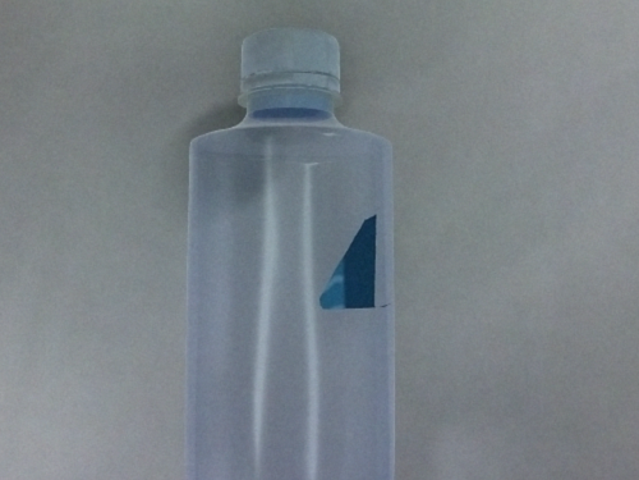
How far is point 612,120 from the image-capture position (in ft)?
0.875

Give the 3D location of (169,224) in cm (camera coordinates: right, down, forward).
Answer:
(-5.2, -0.5, 25.7)

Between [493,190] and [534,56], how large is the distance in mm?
50

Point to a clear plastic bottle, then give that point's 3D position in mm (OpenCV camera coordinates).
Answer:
(260, 474), at (-16, 60, 196)

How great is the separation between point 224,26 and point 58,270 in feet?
0.340

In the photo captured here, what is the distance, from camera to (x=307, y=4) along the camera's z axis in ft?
0.860

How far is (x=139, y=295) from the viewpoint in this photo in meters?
0.256

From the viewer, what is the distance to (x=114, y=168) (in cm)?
25.7

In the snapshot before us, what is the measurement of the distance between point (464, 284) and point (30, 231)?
5.98 inches

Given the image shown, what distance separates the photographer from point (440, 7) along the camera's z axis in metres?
0.265

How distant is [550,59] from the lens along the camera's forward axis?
0.266 m

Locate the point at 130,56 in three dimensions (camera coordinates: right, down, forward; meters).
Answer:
(-0.067, -0.065, 0.258)

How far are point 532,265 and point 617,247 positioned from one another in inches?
1.20

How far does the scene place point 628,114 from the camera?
26.7cm

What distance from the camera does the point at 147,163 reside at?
25.7cm
